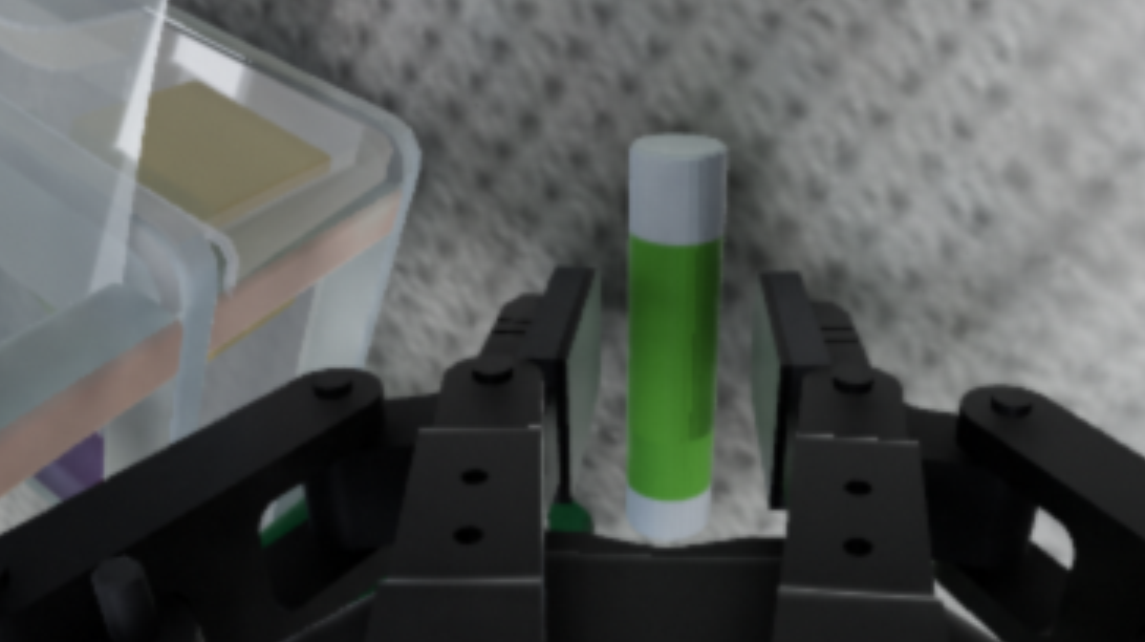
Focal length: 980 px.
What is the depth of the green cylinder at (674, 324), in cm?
16.5
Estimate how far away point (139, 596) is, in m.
0.073
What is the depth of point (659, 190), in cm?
15.1
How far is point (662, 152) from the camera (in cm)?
15.0
